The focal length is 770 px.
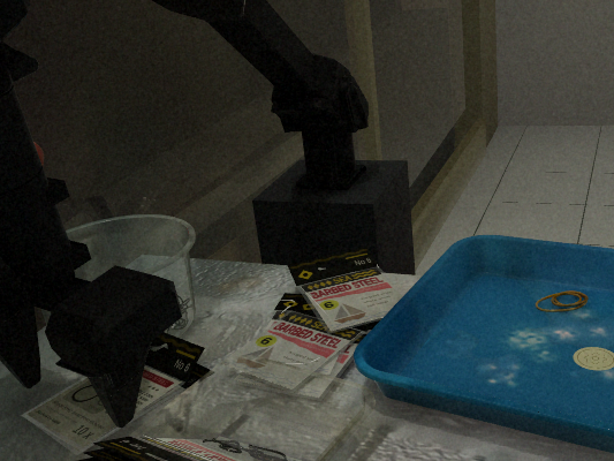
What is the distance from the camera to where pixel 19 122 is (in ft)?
1.32

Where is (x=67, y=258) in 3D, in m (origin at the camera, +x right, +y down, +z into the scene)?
(-0.135, 0.016, 0.438)

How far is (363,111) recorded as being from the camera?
0.83 meters

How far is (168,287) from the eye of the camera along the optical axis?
412 millimetres

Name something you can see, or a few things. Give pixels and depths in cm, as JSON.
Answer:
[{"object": "clear plastic box", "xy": [327, 415], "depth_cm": 45.6}, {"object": "rubber band", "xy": [558, 303], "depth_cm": 54.8}]

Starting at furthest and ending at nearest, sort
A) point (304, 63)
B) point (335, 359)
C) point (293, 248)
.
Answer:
1. point (293, 248)
2. point (304, 63)
3. point (335, 359)

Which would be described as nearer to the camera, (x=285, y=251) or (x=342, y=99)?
(x=342, y=99)

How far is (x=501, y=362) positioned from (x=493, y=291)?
0.324 feet

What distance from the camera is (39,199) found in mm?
415

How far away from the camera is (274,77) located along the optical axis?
750mm

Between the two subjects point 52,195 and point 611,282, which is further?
point 611,282

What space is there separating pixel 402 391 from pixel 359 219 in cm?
36.4

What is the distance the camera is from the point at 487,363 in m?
0.50

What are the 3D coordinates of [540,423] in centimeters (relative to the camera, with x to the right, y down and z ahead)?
(12.8, 10.6, 41.7)

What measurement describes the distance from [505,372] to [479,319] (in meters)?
0.07

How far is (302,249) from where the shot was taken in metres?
0.85

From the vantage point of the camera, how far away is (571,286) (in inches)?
22.74

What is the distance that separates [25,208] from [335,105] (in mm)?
435
